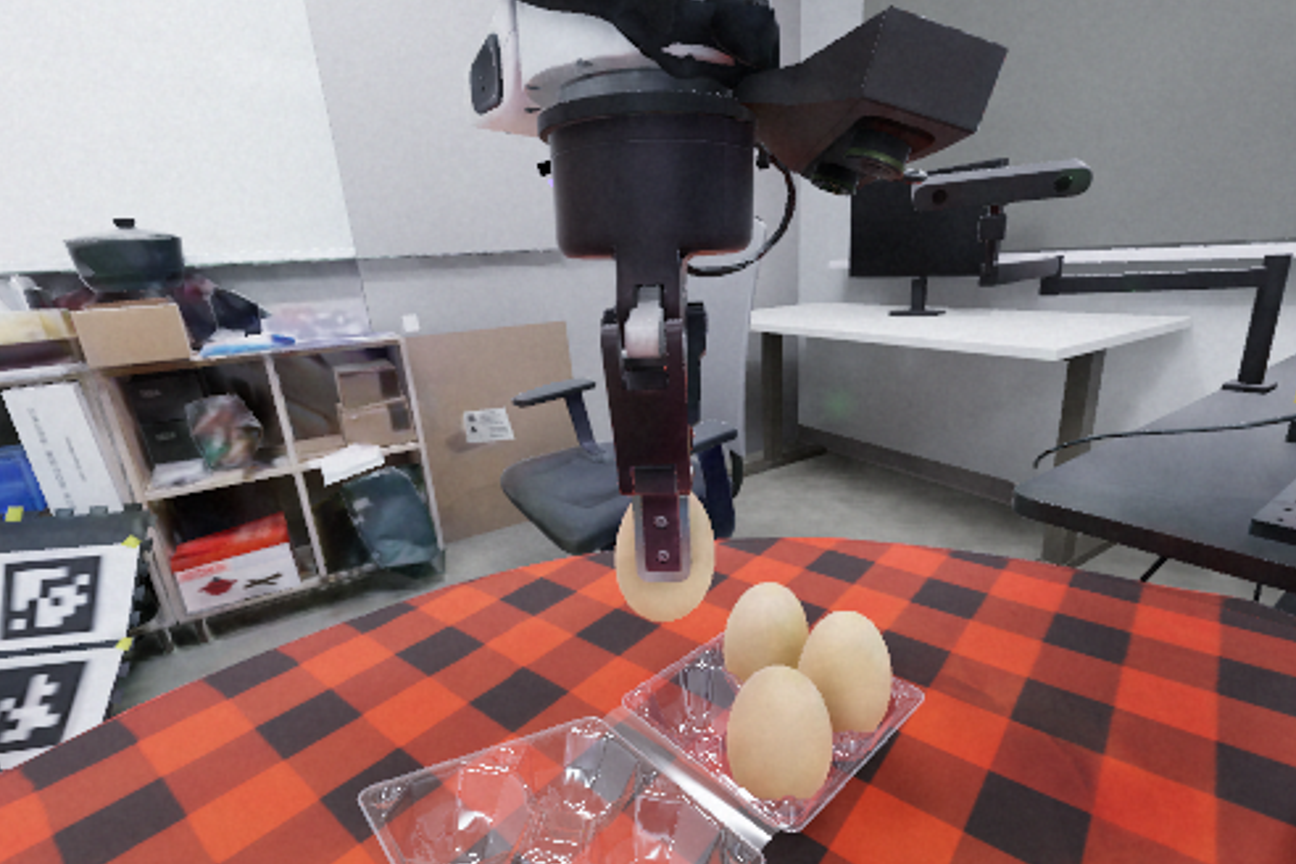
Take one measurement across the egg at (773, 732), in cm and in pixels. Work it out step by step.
Physical size ≈ 4.2 cm
Endpoints: (727, 732), (832, 732)
Apparent size = 832 − 727 = 105 px
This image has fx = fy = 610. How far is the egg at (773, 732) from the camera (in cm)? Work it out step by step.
Distance from the camera = focal length × physical size / apparent size = 610 × 4.2 / 105 = 24.4 cm
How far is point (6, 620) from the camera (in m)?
1.356
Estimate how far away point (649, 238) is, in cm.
19.9
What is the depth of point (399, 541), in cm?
188.9
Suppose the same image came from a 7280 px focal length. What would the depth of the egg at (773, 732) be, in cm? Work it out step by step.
Distance from the camera = focal length × physical size / apparent size = 7280 × 4.2 / 105 = 291.2 cm
